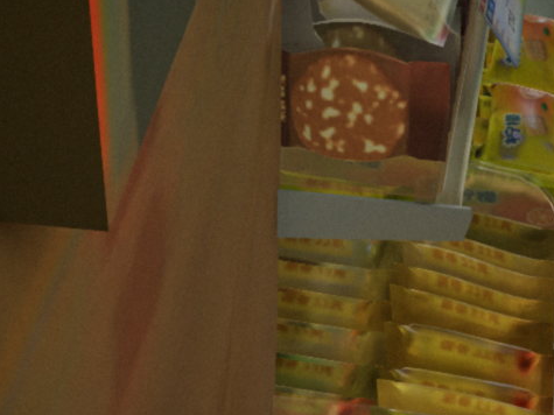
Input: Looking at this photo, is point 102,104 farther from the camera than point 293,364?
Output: no
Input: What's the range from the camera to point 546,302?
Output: approx. 1.222 m
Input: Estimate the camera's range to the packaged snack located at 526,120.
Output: approx. 1.326 m
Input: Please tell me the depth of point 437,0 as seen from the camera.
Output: approx. 0.989 m
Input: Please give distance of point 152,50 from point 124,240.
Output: approx. 0.146 m
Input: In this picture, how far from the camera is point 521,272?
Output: approx. 1.251 m
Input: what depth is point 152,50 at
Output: approx. 0.605 m
